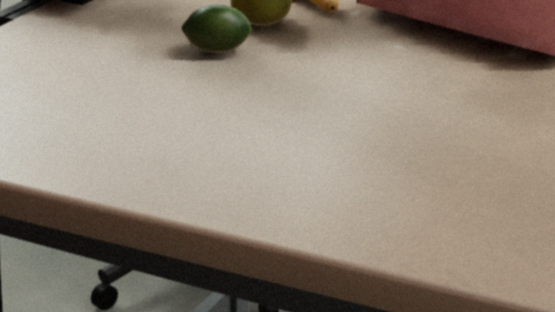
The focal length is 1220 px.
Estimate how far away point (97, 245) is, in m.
1.173
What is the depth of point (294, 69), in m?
1.420
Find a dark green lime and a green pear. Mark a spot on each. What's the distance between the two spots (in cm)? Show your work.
Dark green lime: at (211, 26), depth ≈ 143.1 cm
Green pear: at (262, 9), depth ≈ 153.2 cm
Difference in the image plane ≈ 5.9 cm
Depth difference = 153.2 - 143.1 = 10.1 cm
Distance = sqrt(difference in the image plane^2 + depth difference^2) = sqrt(5.9^2 + 10.1^2) = 11.7 cm
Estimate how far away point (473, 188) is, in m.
1.143
